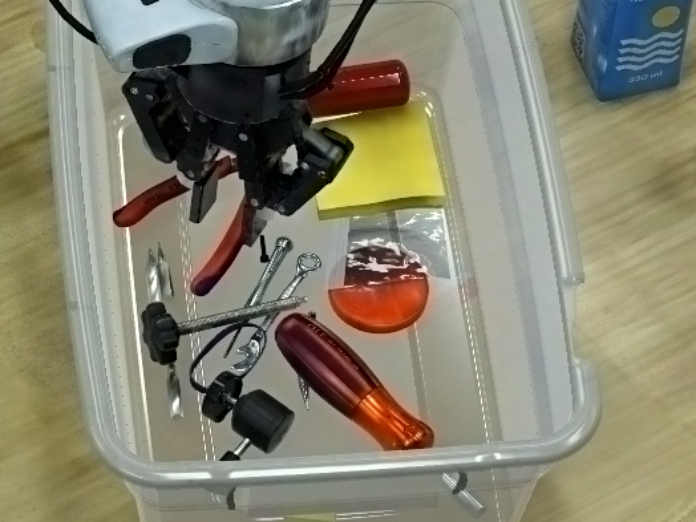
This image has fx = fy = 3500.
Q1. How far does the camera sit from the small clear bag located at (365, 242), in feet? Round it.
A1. 7

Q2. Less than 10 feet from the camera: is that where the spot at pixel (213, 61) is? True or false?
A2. true

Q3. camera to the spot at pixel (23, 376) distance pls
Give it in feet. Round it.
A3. 7

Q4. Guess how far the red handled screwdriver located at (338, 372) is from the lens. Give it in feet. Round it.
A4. 6

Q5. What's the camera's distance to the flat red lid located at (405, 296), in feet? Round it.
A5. 7

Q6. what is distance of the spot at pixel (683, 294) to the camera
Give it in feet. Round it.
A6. 7

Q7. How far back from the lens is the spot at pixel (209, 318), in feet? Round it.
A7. 7

